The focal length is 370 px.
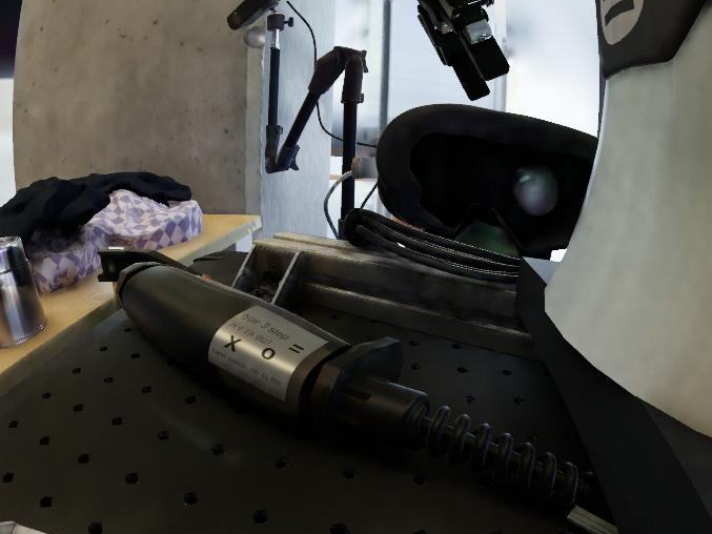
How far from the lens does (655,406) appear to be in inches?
2.55

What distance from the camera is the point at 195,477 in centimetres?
10.8

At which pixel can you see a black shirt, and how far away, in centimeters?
(64, 203), 28.5 centimeters

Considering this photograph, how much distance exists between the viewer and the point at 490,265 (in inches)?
7.67

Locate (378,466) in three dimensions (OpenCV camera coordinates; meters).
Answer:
(0.009, 0.072, 0.122)

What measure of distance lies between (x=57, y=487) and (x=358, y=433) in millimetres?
116

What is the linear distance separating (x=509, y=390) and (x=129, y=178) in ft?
1.756

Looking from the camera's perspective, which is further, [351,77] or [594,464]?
[351,77]

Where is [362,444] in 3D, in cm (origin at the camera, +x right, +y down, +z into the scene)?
(0.3, 6.8, 13.3)

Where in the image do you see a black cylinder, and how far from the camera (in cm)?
(317, 377), 13.0 cm

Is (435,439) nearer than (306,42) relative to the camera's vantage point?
Yes

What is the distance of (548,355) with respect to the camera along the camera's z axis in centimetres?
13.3

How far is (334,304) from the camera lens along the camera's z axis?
0.811 feet

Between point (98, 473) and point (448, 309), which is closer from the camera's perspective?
point (98, 473)

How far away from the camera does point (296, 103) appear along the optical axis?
843mm

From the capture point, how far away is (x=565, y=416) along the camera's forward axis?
147 millimetres

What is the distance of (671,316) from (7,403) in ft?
0.931

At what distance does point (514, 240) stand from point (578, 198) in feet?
0.212

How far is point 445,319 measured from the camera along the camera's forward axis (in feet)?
0.701
